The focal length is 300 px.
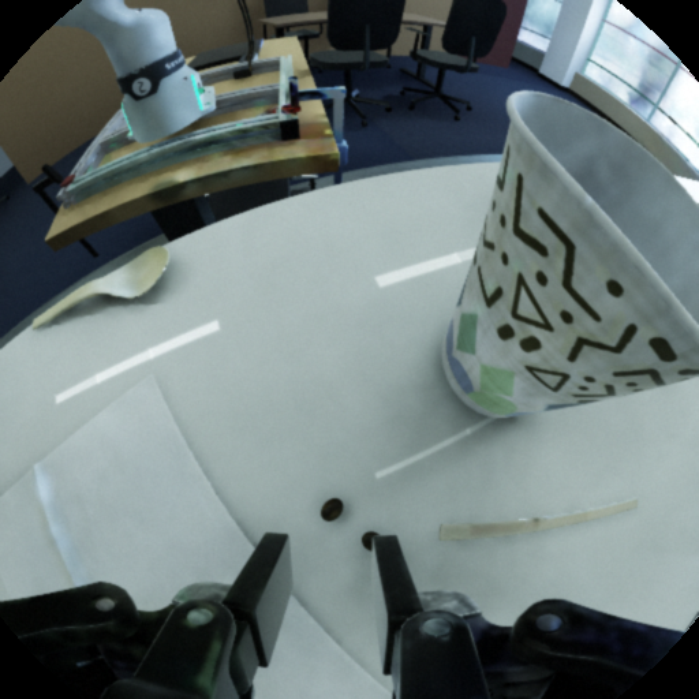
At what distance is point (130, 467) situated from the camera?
11.4 cm

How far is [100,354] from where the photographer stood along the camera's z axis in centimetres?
13.9

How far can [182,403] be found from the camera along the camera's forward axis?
13.0 cm

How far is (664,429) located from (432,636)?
22.6cm

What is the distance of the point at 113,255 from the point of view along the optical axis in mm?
1260

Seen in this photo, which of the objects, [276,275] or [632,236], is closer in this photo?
[632,236]

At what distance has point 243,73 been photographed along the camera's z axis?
541 mm

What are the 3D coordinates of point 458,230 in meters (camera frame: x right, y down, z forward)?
(0.069, -0.076, 0.174)

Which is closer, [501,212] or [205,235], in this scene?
[501,212]

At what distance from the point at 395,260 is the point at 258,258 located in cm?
7.7

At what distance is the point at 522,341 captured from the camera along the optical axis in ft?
0.22

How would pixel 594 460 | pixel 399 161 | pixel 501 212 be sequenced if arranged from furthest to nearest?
pixel 399 161, pixel 594 460, pixel 501 212

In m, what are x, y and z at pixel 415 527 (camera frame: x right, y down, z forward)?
(0.028, 0.076, 0.112)

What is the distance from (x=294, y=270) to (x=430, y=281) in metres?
0.07

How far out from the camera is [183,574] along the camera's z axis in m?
0.10

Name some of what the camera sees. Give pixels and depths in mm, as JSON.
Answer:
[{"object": "wooden stir stick", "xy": [518, 527], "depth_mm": 109}, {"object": "spoon", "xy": [153, 260], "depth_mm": 158}, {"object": "paper coffee cup", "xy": [613, 286], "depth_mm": 35}]

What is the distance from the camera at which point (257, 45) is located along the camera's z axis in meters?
0.69

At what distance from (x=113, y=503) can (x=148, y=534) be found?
26 millimetres
